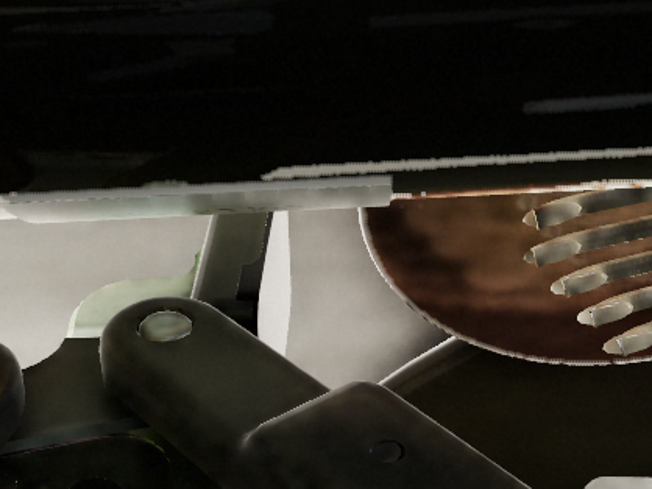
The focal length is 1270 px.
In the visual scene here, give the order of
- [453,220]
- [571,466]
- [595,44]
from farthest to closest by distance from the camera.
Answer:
[571,466]
[453,220]
[595,44]

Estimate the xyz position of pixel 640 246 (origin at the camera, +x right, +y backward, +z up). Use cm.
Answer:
(4.1, -16.4, 0.0)

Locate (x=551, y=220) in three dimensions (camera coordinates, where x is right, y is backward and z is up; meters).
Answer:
(0.027, -0.154, 0.003)

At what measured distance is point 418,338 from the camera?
0.200 meters

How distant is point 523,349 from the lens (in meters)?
0.173

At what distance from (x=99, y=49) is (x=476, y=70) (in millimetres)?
24

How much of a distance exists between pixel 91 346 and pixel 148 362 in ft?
0.050

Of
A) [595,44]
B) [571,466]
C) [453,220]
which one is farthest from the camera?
[571,466]

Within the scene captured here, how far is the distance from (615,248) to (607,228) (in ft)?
0.033

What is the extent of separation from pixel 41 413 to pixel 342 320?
0.090 m

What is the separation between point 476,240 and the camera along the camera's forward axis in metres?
0.165

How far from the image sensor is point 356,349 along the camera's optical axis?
0.660 ft

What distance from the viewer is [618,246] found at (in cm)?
16.5

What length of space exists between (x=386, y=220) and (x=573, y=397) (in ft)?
0.168

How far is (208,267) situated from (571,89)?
55 mm

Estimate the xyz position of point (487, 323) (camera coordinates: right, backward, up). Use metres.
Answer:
(0.022, -0.171, -0.010)

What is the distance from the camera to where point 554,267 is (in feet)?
0.546

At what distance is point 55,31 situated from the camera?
0.077 meters

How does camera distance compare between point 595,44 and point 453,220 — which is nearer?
point 595,44

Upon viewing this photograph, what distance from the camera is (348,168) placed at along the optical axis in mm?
91

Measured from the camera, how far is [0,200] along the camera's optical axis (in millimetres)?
95

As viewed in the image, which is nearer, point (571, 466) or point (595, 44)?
point (595, 44)
